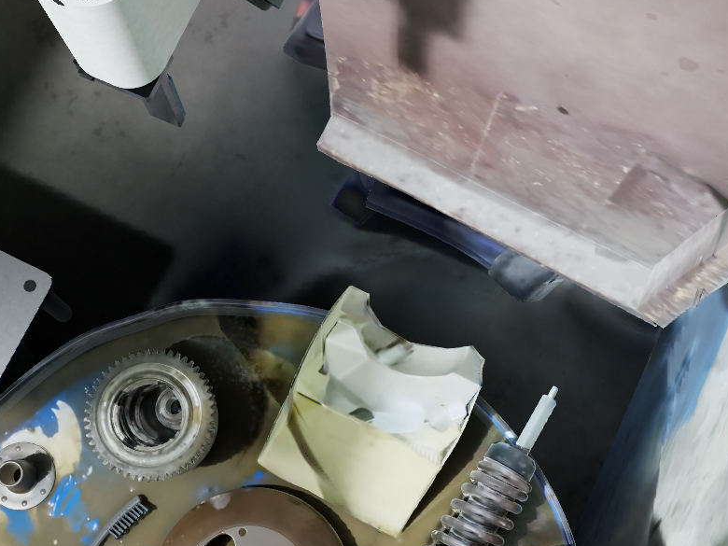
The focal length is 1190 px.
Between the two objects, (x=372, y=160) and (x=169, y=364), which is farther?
(x=372, y=160)

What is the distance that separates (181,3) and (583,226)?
0.555 meters

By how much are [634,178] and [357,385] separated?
0.887 feet

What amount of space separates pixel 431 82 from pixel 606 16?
0.222 m

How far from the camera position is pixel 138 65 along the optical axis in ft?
1.721

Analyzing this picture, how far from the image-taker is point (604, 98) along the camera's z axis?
0.772 m

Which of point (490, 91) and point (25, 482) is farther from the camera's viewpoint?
point (25, 482)

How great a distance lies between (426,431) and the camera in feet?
3.126

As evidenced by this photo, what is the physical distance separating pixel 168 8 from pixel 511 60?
12.75 inches

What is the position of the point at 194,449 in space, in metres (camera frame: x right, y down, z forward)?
(-0.131, 0.137, 0.922)

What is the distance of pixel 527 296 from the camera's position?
1254 millimetres

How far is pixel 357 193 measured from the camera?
1.488 metres

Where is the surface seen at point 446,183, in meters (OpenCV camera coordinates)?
(0.072, -0.078, 1.035)

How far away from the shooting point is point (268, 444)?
3.219 feet

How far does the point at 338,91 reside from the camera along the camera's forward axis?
990 millimetres

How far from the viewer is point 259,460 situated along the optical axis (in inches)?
38.78

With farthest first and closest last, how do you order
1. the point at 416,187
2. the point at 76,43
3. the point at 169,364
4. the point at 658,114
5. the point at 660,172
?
the point at 416,187, the point at 169,364, the point at 660,172, the point at 658,114, the point at 76,43
